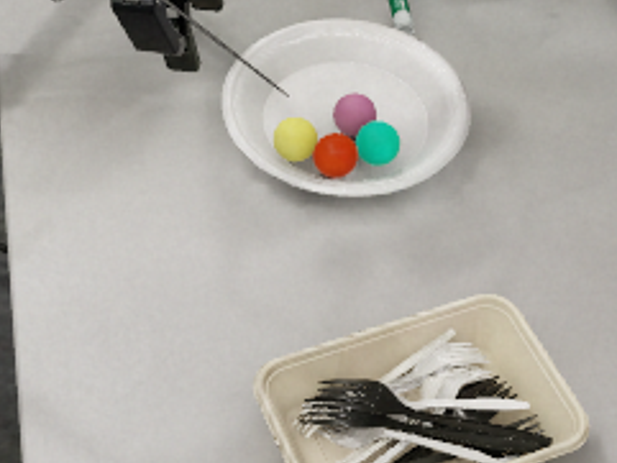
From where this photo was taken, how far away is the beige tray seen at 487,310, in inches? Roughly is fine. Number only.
45

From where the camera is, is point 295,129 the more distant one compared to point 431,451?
Yep.

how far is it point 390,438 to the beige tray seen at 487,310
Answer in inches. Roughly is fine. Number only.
5

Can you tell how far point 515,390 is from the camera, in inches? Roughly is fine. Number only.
44

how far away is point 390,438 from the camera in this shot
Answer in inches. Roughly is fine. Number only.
43

